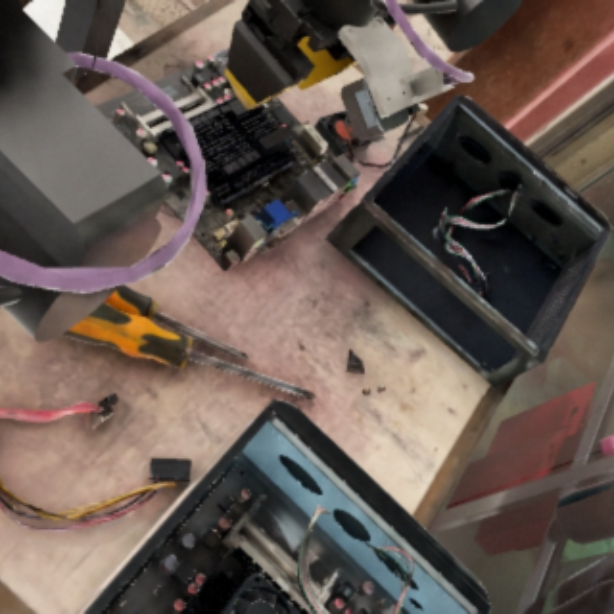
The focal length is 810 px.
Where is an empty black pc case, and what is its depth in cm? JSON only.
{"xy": [480, 263], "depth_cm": 73.6}
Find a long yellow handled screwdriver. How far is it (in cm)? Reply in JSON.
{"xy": [94, 330], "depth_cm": 52.7}
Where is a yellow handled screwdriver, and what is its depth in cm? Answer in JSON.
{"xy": [118, 300], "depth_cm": 55.2}
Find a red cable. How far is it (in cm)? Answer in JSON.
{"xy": [98, 413], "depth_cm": 50.8}
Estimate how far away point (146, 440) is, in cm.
53.4
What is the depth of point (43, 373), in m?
0.527
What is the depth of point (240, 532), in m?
0.521
